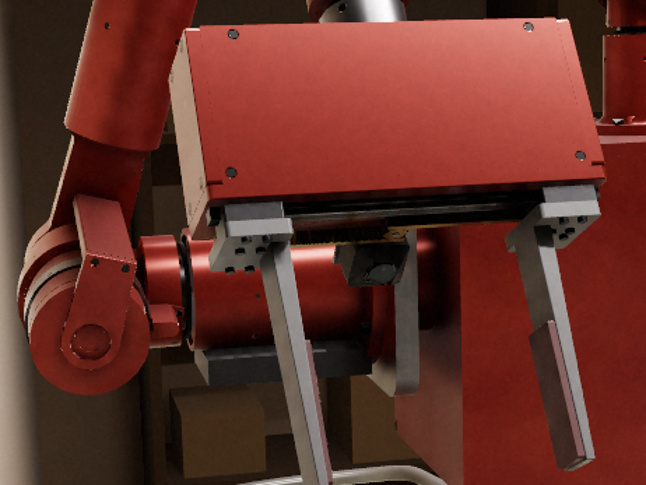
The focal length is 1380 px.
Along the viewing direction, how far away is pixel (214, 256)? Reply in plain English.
Pixel (214, 256) appears at a camera distance of 0.530 m.
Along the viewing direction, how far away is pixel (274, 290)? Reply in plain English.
Pixel (274, 290) appears at a camera distance of 0.521 m.
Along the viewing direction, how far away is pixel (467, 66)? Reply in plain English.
Pixel (467, 66) appears at a camera distance of 0.559 m.
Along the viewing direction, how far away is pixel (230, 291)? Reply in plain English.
Pixel (230, 291) appears at a camera distance of 0.881 m.
